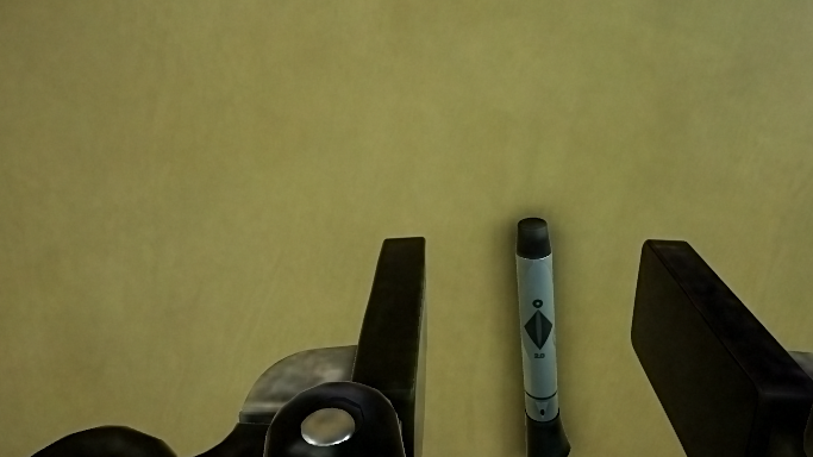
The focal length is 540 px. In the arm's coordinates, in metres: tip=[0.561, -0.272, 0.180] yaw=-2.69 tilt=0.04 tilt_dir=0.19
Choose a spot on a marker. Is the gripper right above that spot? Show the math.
Marker: pixel (536, 396)
Spot straight below the gripper: (494, 113)
Gap right in the image: about 0.022 m
Gap up in the image: about -0.129 m
Image right, in the arm's axes = (cos(yaw), sin(yaw)) = (cos(-2.69), sin(-2.69)) = (-0.900, -0.436)
Image up, in the arm's axes = (-sin(yaw), cos(yaw)) = (0.436, -0.900)
Move = gap right * image right + gap up * image up = 0.022 * (-0.900, -0.436) + (-0.129) * (0.436, -0.900) = (-0.076, 0.107) m
Target = tip + move = (0.561, -0.272) + (-0.076, 0.107) = (0.485, -0.165) m
Distance to move = sqrt((-0.076)^2 + 0.107^2) = 0.131 m
Lined up (within 0.02 m)? 0.131 >= 0.02, so no
